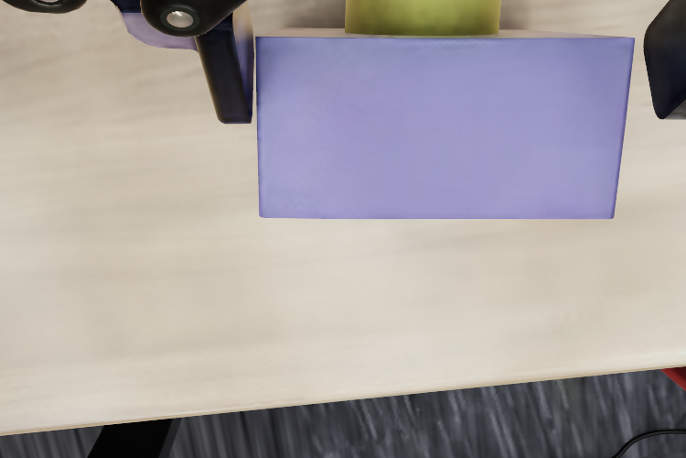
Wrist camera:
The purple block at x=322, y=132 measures 37 millimetres across.
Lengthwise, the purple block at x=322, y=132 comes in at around 74 millimetres.
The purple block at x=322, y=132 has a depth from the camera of 145 millimetres.
